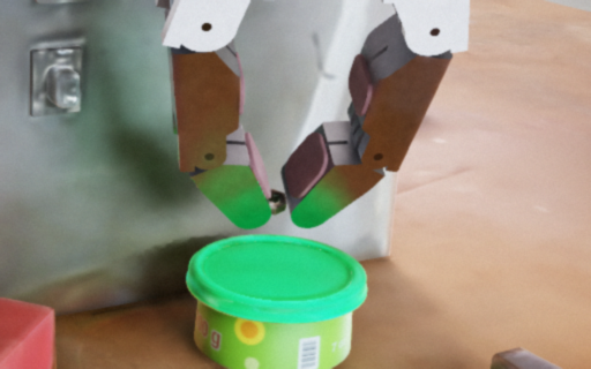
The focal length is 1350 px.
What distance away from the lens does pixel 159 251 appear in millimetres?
769

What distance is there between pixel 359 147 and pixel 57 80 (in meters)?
0.156

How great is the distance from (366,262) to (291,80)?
0.460 feet

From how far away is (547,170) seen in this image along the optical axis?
1.046 meters

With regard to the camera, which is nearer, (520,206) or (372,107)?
(372,107)

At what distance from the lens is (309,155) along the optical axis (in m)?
0.699

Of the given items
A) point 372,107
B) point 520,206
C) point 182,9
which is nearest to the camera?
point 182,9

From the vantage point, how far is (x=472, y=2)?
1.596 m

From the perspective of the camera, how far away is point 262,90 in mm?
768

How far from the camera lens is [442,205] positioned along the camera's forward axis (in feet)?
3.135

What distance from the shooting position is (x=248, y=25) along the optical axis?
2.457 feet

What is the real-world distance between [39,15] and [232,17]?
0.129 meters

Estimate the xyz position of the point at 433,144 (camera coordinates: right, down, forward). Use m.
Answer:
(0.110, -0.032, 1.083)

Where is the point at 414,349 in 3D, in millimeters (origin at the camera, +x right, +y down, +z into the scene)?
(66, 91, 743)

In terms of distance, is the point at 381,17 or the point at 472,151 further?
the point at 472,151

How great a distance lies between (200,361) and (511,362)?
16.2 cm

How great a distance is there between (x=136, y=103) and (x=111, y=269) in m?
0.097

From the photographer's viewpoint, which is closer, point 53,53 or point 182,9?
point 182,9

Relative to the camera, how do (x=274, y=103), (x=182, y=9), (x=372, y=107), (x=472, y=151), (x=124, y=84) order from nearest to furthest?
(x=182, y=9), (x=372, y=107), (x=124, y=84), (x=274, y=103), (x=472, y=151)

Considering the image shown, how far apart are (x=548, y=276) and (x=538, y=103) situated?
0.393 metres

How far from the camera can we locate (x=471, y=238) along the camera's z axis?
2.961 feet

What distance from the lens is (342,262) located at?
74.1 cm

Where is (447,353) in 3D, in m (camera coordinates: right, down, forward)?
(0.083, 0.093, 0.742)
